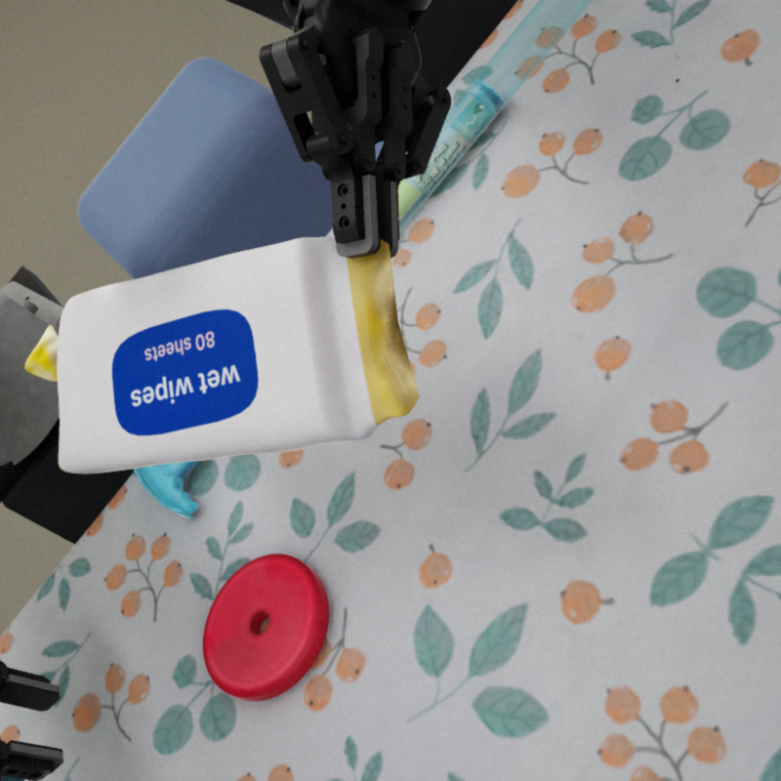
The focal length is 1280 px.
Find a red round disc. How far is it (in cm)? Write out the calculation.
Position in the image: (232, 660)
Endpoints: (232, 695), (300, 560)
Size in the image = √((300 − 232)² + (695 − 560)²) = 151 px
True size ≈ 9.7 cm
Depth = focal length × true size ÷ size in the image = 1280 × 9.7 ÷ 151 = 82.2 cm
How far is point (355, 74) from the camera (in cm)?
61.7
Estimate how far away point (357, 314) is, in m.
0.630
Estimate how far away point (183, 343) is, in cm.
67.1
